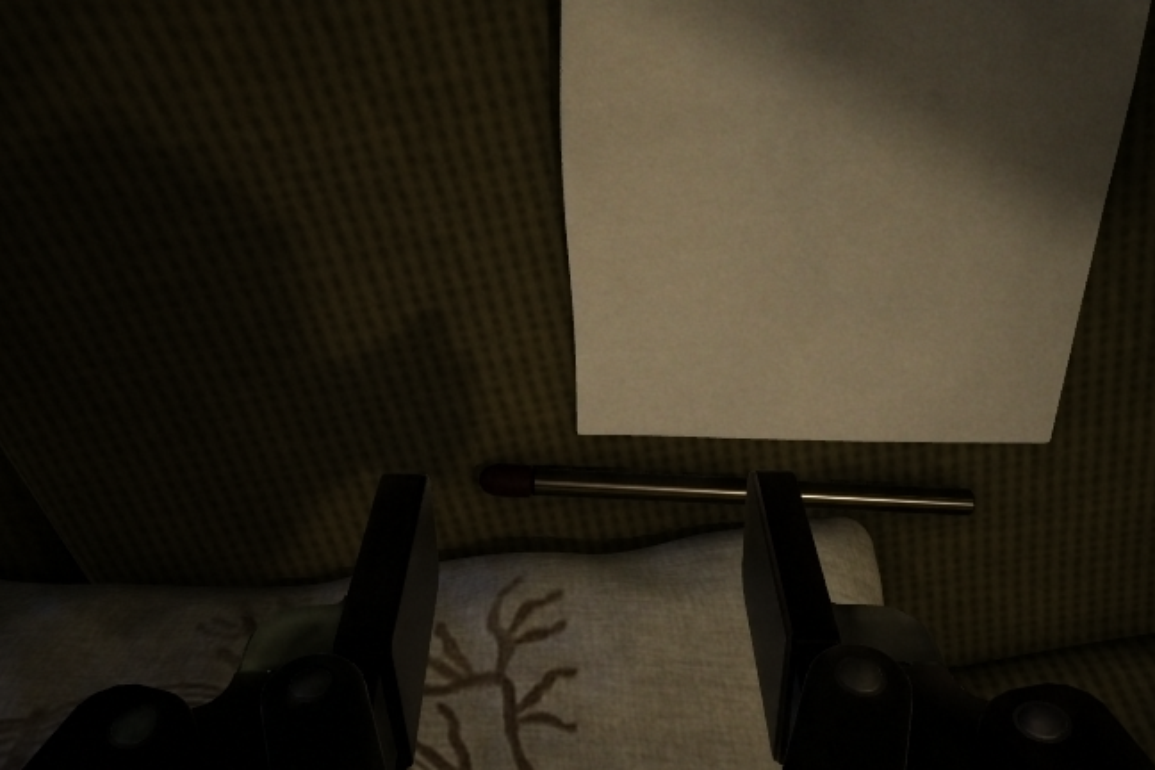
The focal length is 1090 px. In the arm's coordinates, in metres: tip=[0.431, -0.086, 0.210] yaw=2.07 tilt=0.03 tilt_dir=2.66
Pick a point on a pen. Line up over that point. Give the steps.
Pen: pixel (564, 483)
Going straight down, the gripper lands at: (583, 147)
Gap right in the image ≈ -0.009 m
Gap up in the image ≈ -0.116 m
Image right, in the arm's axes = (cos(yaw), sin(yaw)) = (cos(2.07), sin(2.07)) = (-0.479, 0.878)
Image up, in the arm's axes = (-sin(yaw), cos(yaw)) = (-0.878, -0.479)
Move = gap right × image right + gap up × image up = -0.009 × (-0.479, 0.878) + (-0.116) × (-0.878, -0.479) = (0.106, 0.048) m
New position = tip + move = (0.431, -0.086) + (0.106, 0.048) = (0.537, -0.038) m
Length of the move = √(0.106² + 0.048²) = 0.116 m
Lined up to begin with (within 0.02 m)? 0.116 ≥ 0.02, so no
